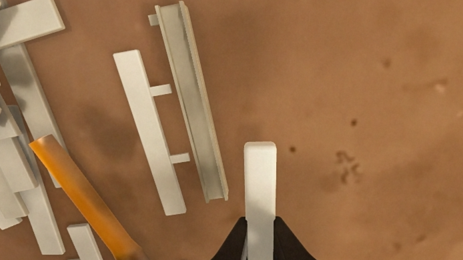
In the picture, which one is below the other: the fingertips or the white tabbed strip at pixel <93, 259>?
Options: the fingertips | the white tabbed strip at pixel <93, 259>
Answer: the white tabbed strip at pixel <93, 259>
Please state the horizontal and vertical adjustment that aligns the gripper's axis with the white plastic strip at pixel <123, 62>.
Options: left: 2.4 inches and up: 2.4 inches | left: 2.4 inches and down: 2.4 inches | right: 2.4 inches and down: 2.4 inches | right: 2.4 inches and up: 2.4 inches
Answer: left: 2.4 inches and up: 2.4 inches
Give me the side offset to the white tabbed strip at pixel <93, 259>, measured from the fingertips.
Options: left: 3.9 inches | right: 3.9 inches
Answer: left: 3.9 inches
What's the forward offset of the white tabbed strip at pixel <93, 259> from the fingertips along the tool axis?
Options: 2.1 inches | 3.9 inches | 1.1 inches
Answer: 1.1 inches
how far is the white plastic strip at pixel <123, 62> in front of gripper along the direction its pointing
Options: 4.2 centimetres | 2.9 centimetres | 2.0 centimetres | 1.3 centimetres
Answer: 4.2 centimetres
